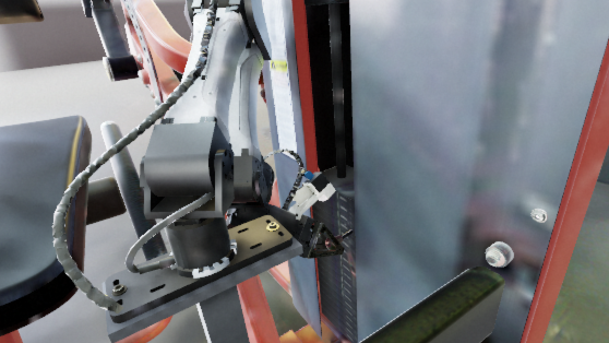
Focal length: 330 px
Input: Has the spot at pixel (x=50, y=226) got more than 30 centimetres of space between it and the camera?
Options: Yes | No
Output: Yes
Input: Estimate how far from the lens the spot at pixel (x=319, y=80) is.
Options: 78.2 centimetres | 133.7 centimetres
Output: 78.2 centimetres
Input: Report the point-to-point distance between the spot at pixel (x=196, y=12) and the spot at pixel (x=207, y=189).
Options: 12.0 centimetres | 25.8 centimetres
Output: 25.8 centimetres
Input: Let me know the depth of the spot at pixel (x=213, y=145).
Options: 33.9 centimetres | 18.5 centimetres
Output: 33.9 centimetres
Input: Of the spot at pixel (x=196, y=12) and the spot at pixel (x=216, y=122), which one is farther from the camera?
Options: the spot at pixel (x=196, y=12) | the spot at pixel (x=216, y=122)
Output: the spot at pixel (x=196, y=12)
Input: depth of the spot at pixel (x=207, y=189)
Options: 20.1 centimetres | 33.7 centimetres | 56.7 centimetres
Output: 33.7 centimetres
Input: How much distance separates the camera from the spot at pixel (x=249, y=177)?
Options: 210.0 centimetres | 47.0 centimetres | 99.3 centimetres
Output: 47.0 centimetres
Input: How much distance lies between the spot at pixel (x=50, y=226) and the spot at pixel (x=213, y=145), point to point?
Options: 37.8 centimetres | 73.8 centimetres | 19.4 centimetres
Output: 37.8 centimetres
